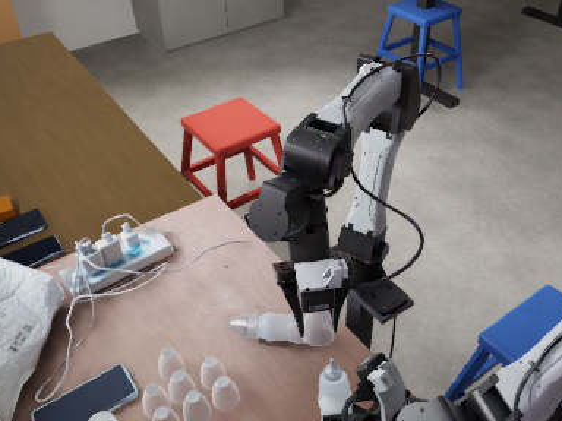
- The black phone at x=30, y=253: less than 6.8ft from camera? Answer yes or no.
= yes
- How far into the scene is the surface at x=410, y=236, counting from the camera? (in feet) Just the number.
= 7.6
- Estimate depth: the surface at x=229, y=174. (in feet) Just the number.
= 8.8
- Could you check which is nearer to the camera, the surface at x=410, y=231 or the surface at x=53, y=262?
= surface at x=53, y=262
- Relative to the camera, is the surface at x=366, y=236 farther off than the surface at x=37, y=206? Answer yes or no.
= no
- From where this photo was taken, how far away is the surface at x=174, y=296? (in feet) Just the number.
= 3.7
